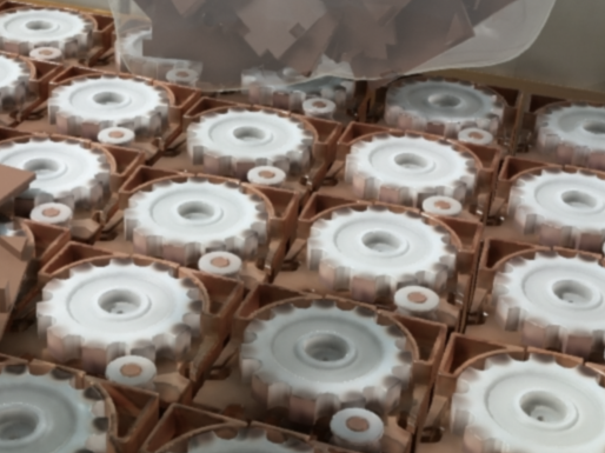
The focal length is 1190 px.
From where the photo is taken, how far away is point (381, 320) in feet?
1.112

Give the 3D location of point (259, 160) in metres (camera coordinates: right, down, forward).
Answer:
(-0.015, -0.023, 0.418)

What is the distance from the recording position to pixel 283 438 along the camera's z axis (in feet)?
0.959

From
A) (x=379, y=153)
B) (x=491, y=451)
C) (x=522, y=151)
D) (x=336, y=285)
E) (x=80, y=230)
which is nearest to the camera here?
(x=491, y=451)

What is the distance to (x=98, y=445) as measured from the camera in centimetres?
28.8

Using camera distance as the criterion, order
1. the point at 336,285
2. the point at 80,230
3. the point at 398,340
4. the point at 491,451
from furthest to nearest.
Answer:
the point at 80,230 > the point at 336,285 > the point at 398,340 > the point at 491,451

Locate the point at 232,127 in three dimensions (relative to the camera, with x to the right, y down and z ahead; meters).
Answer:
(-0.026, -0.037, 0.440)

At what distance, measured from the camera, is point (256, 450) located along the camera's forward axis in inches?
11.22

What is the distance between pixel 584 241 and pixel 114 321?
0.155 metres

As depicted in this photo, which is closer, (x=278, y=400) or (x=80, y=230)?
(x=278, y=400)

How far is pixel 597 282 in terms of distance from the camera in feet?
1.185

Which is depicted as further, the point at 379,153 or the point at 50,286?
the point at 379,153

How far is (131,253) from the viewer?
1.226ft

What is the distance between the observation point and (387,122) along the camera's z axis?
46.7 centimetres

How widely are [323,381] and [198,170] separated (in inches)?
5.36

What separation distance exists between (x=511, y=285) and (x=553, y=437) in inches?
2.64

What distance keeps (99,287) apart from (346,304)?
71 mm

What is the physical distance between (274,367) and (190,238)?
69mm

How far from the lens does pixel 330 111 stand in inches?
17.94

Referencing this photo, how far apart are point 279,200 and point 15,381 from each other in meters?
0.127

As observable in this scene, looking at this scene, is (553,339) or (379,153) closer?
(553,339)

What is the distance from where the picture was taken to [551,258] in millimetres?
370

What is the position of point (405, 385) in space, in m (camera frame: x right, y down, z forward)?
(0.028, 0.042, 0.321)
